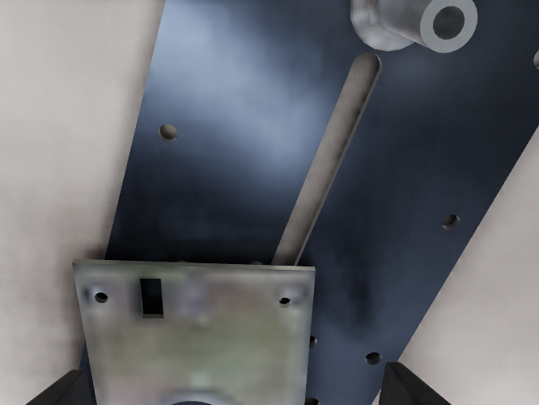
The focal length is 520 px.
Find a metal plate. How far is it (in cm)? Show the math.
Pixel: (235, 329)
Opposite edges: (89, 362), (307, 364)
Size in pixels = √((307 - 89)² + (364 - 362)²) = 218 px
Actual size ≈ 4.9 cm
Depth = focal length · actual size / size in pixels = 520 · 4.9 / 218 = 11.7 cm
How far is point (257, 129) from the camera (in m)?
0.098
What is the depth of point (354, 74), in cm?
9.8
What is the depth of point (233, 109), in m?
0.097
